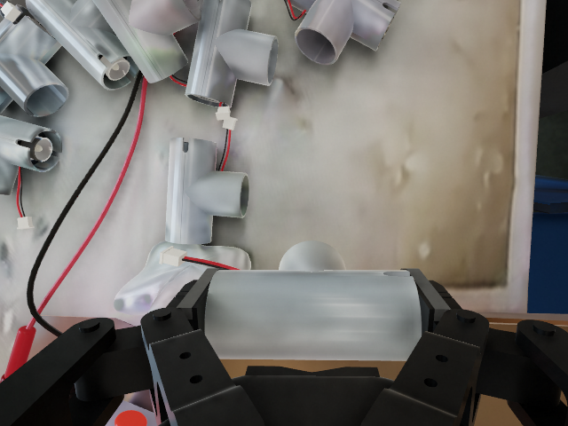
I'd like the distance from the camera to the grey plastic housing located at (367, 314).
11.6 cm

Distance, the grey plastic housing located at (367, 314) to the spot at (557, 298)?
45.9 cm

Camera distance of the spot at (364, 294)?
11.9 cm

